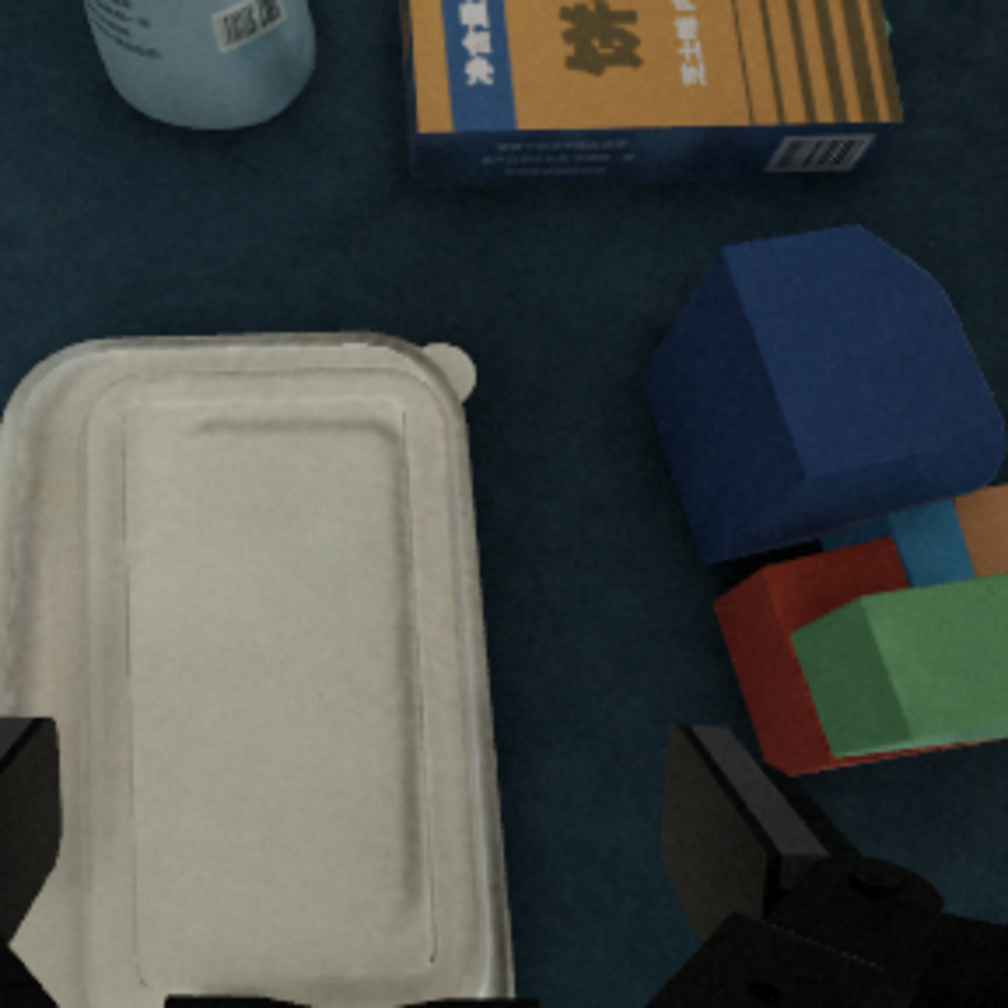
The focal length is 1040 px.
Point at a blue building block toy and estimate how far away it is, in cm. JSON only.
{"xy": [855, 393], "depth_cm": 24.2}
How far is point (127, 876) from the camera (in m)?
0.219
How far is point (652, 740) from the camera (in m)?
0.286
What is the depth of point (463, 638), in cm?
24.6
